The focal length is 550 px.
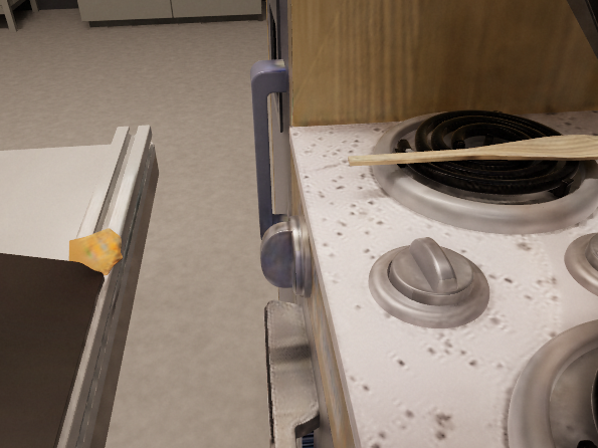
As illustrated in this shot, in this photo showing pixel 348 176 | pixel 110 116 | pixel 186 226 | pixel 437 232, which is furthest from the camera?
pixel 110 116

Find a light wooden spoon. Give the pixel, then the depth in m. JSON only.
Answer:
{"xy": [560, 152], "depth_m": 0.315}

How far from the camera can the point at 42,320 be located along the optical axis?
19.2 cm

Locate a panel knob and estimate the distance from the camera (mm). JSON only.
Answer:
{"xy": [281, 242], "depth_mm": 350}

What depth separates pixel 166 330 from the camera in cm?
105.9

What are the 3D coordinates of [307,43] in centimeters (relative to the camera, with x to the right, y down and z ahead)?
(0.5, -11.8, 36.1)

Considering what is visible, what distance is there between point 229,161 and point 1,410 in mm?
1478

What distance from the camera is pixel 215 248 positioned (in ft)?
4.17

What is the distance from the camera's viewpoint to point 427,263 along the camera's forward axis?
0.782ft

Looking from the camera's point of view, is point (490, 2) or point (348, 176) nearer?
point (348, 176)

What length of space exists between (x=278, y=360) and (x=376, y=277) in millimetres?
163

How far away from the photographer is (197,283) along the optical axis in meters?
1.17

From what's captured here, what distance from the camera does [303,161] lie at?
1.157 ft

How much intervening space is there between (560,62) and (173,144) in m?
1.45

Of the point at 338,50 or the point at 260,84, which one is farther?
the point at 260,84

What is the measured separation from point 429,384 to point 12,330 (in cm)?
15.1

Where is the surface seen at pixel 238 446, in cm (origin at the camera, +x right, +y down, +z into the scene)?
(-9.4, 34.6, 85.7)

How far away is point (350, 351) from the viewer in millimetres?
222

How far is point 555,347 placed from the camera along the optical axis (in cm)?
20.8
